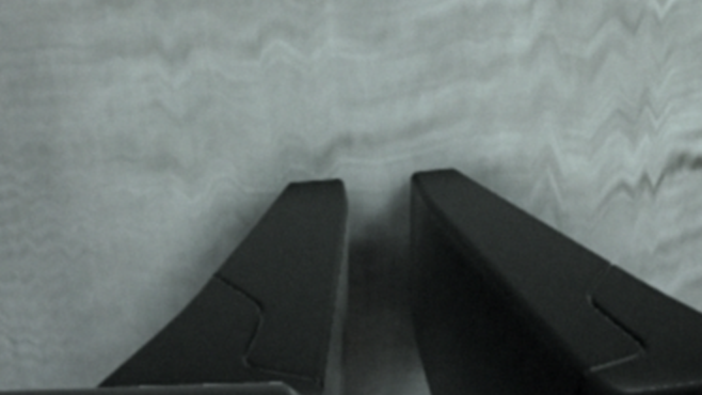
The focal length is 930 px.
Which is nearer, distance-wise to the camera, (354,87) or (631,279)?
(631,279)

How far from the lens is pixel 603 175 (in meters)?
0.11

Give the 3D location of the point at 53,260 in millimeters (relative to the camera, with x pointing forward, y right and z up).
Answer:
(102, -33, -7)

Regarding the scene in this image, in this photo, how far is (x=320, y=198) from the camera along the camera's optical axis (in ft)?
0.32

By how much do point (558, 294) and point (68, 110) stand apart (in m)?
0.05

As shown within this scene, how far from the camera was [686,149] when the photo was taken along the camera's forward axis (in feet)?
0.38

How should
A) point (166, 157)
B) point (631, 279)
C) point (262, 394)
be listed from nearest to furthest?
point (262, 394) → point (631, 279) → point (166, 157)

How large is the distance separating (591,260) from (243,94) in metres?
0.04

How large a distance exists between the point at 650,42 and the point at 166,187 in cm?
5.7

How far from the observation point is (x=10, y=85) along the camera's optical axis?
96 millimetres

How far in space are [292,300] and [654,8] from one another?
61mm

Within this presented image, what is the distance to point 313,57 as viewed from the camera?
0.10 m

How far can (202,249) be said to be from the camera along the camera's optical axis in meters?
0.10

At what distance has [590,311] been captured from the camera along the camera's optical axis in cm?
7.2

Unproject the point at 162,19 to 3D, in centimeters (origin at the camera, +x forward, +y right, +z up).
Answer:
(9.4, -1.9, 1.8)

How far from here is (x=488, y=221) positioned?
0.09 metres

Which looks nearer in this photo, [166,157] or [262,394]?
[262,394]

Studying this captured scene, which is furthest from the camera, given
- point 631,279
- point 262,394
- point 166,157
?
point 166,157

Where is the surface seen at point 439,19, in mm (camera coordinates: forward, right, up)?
(101, 9, 19)

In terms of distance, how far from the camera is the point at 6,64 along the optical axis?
0.313 feet

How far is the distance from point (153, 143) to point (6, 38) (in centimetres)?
1.9

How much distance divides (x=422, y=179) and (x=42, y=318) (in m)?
0.05

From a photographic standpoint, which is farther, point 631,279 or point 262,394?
point 631,279
